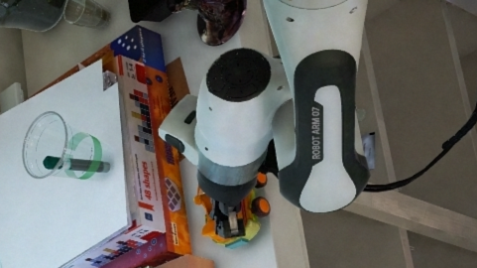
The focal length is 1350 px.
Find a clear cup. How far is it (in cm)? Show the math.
Pixel: (48, 129)
Edge pixels: (22, 144), (111, 147)
Size in the image = √((111 - 22)² + (147 - 144)²) = 89 px
Actual size ≈ 12.6 cm
Distance from the camera = focal length × actual size / size in the image = 1350 × 12.6 / 89 = 191.1 cm
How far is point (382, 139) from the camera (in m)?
2.184
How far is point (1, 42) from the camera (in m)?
2.287
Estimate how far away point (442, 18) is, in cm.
247.6
